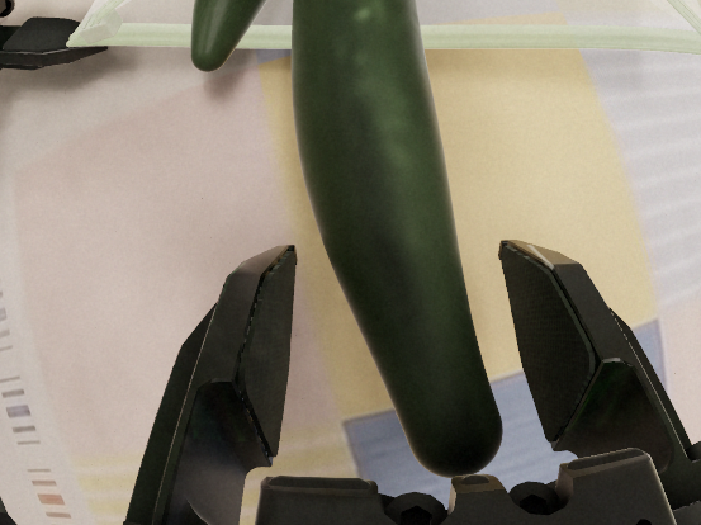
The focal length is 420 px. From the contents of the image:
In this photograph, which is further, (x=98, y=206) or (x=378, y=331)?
(x=98, y=206)

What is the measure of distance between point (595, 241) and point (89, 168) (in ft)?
0.719

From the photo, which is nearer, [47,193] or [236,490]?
[236,490]

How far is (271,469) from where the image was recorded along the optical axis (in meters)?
0.152

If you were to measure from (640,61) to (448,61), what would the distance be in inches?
3.92

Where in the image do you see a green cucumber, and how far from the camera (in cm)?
(374, 29), 9.3 cm

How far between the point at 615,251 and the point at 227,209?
15.7 cm

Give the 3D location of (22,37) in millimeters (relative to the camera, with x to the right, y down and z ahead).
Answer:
(-145, -97, 124)

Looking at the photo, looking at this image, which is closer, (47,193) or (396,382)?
(396,382)

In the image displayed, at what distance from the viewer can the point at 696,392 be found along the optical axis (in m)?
0.143

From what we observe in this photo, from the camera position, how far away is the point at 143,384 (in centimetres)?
15.5

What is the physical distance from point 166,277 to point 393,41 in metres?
0.121

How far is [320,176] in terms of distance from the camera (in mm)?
91

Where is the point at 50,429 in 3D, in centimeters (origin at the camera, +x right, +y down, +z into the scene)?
(-14.8, 8.2, 15.7)

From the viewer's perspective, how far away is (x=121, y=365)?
15.6 centimetres

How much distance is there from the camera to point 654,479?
0.084ft

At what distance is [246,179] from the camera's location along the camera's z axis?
0.156 meters

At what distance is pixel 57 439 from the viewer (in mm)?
157
